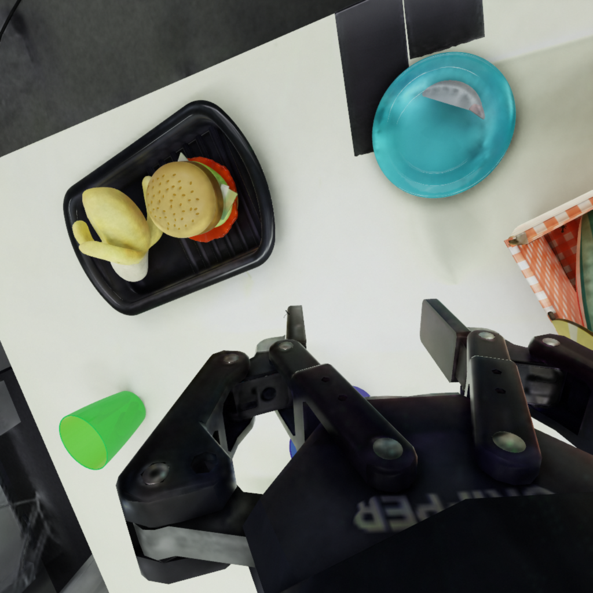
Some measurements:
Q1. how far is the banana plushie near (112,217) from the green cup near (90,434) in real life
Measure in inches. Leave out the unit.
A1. 12.6

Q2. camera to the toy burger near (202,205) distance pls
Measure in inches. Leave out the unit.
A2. 12.2

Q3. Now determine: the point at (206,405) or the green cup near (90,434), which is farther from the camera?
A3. green cup near (90,434)

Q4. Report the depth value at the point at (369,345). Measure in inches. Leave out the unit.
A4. 14.1

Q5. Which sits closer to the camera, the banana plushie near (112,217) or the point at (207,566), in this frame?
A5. point at (207,566)

